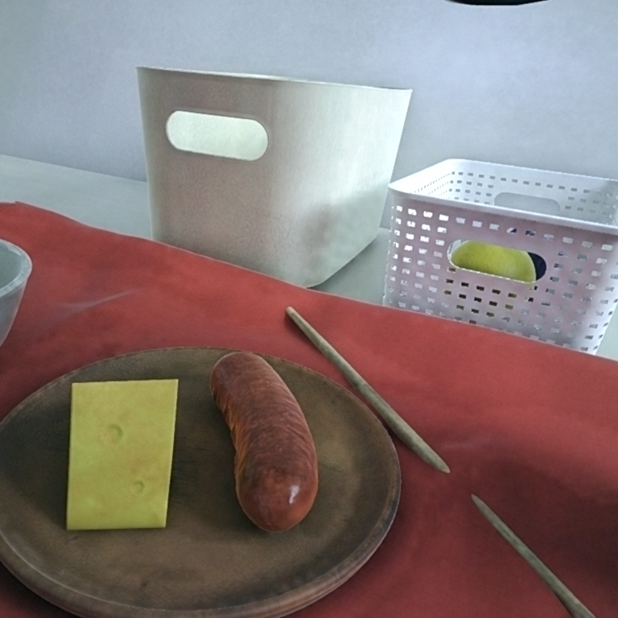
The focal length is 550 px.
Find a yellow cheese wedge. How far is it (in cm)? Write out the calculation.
Position in the image: (113, 455)
Edges: (118, 528), (124, 381)
Size in the image = √((124 - 118)² + (528 - 381)²) = 147 px
Actual size ≈ 4.7 cm
Depth = focal length × actual size / size in the image = 550 × 4.7 / 147 = 17.6 cm
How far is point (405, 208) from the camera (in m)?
0.34
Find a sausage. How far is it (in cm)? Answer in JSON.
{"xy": [283, 460], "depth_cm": 17.4}
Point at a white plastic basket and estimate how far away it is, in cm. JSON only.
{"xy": [603, 260], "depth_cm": 42.8}
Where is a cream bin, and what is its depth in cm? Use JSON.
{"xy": [253, 208], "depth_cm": 38.2}
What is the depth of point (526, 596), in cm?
16.5
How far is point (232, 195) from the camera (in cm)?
38.4
